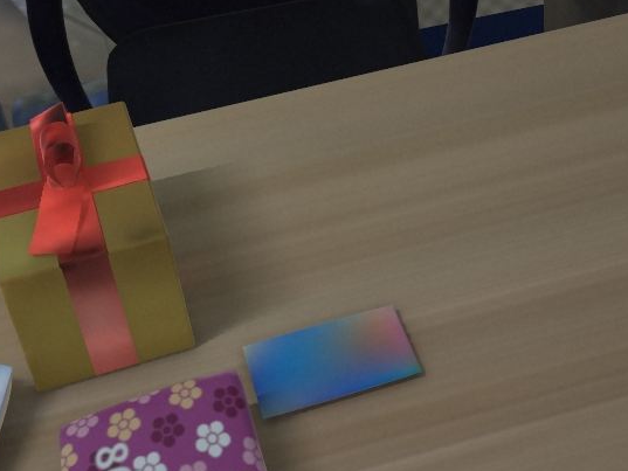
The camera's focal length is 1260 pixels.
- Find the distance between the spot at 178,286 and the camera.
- around 1.013 metres
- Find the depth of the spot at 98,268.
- around 0.978 metres
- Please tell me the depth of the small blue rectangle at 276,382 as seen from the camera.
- around 1.003 metres
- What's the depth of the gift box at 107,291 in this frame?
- around 0.994 metres
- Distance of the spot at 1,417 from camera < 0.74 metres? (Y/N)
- N
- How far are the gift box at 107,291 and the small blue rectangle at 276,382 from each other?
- around 0.151 metres
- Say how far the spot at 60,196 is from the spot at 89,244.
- around 0.062 metres
